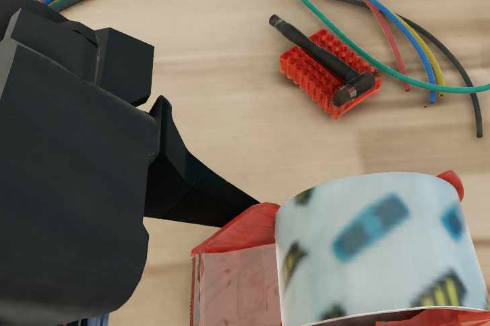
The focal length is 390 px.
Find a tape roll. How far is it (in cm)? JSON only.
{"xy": [353, 282], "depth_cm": 12.8}
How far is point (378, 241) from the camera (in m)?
0.132
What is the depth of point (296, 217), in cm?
15.0
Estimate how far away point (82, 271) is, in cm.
6.7
